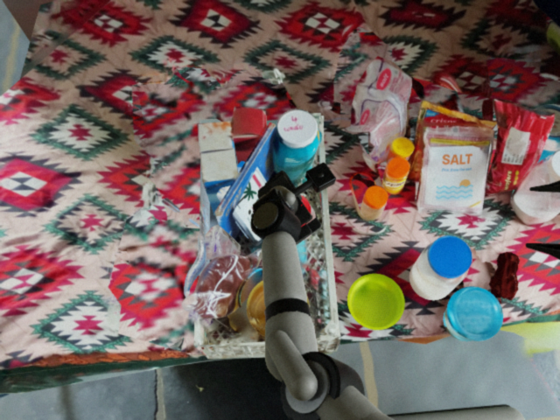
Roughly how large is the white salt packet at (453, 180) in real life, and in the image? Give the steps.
Physical size ≈ 19.3 cm
Edges: (450, 212), (459, 125)
Size in pixels = sqrt((459 - 450)^2 + (212 - 125)^2) = 87 px
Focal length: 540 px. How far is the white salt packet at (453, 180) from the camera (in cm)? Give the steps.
Depth = focal length * physical size / size in pixels = 540 * 19.3 / 87 = 119.8 cm
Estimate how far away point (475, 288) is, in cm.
106.8
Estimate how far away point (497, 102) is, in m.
1.136
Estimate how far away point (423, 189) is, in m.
1.210
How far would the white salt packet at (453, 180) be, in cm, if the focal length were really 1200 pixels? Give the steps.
Depth = focal length * physical size / size in pixels = 1200 * 19.3 / 87 = 266.2 cm
